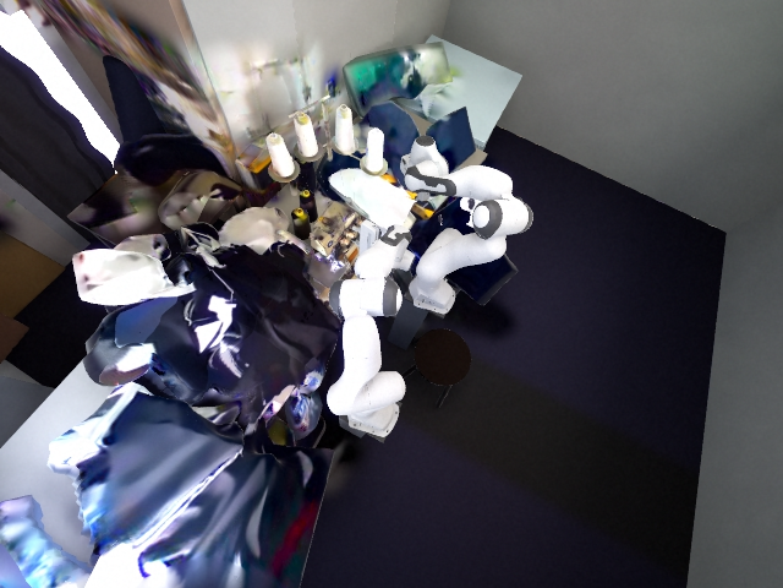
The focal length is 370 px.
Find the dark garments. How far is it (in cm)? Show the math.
Location: (124, 440)
Endpoints: (97, 408), (174, 508)
Apparent span = sqrt((174 - 97)^2 + (508 - 408)^2) = 126 px
Real span ≈ 38.8 cm
Depth = focal length * real span / apparent span = 370 * 38.8 / 126 = 113.9 cm
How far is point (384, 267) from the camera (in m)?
1.122
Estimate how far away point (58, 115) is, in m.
1.918
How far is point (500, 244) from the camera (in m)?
1.187
